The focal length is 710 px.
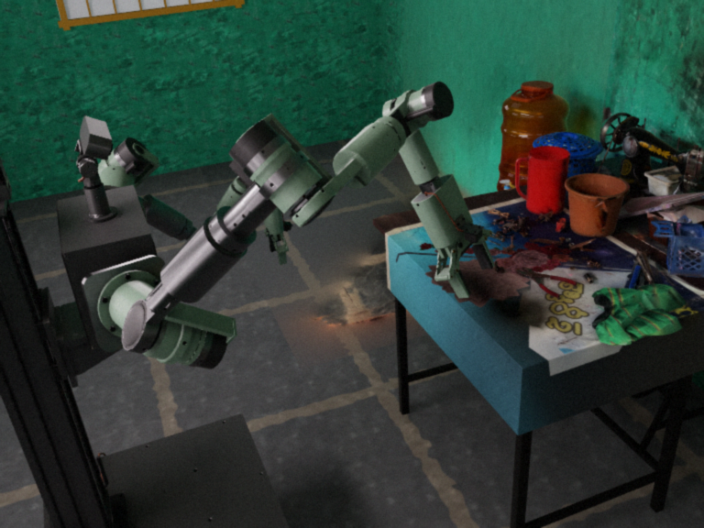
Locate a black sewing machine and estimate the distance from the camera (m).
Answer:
(636, 167), 2.327 m

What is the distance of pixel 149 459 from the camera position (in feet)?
6.59

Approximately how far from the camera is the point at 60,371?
148.8cm

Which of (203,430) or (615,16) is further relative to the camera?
(615,16)

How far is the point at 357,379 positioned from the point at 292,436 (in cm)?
38.5

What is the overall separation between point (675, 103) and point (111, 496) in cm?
222.3

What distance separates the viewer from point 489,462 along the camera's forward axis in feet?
7.89

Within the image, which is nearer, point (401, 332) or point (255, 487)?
point (255, 487)

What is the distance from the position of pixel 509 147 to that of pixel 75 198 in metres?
1.86

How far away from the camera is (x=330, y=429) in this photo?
2.60 m

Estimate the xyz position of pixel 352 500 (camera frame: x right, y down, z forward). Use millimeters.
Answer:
(1, 767, 2303)

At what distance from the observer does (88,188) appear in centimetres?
142.5

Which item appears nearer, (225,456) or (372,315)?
(225,456)

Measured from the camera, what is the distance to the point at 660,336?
171.7 cm

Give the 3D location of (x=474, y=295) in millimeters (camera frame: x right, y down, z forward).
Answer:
(321, 83, 1859)

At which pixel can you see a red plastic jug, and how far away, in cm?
[550, 179], 216.0 cm

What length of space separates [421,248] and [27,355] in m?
1.11

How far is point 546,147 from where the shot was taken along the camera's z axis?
7.331ft

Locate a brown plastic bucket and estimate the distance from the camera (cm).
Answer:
(599, 206), 201.7 cm

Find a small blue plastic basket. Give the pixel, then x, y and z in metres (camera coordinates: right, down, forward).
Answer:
(688,230), at (0.894, -0.089, 1.880)

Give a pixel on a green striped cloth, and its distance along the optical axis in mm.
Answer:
(640, 319), 1695 mm

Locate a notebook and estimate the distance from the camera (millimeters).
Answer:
(643, 203), 2109 millimeters

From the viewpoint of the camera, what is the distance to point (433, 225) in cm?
118.5
